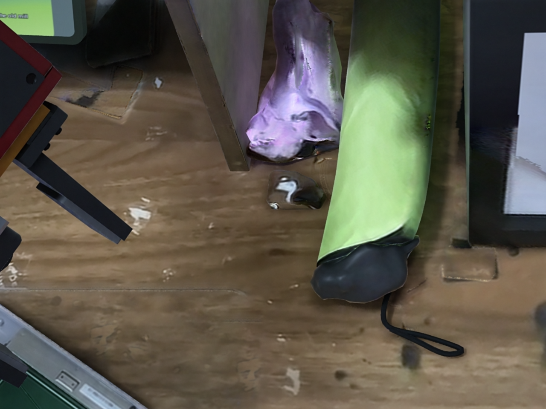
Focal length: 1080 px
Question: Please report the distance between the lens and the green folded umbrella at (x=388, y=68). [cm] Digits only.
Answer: 70.7

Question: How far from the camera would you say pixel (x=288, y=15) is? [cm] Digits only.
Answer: 70.6

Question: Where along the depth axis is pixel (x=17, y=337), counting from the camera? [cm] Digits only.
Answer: 69.9

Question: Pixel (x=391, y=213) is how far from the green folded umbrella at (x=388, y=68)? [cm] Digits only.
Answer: 10.7

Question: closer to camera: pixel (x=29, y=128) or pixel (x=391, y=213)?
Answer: pixel (x=29, y=128)

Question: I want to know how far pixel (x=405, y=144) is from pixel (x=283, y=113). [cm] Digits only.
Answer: 8.2

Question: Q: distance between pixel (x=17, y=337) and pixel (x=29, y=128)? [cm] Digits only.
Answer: 29.5

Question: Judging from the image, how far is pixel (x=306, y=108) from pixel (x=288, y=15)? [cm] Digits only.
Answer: 6.2

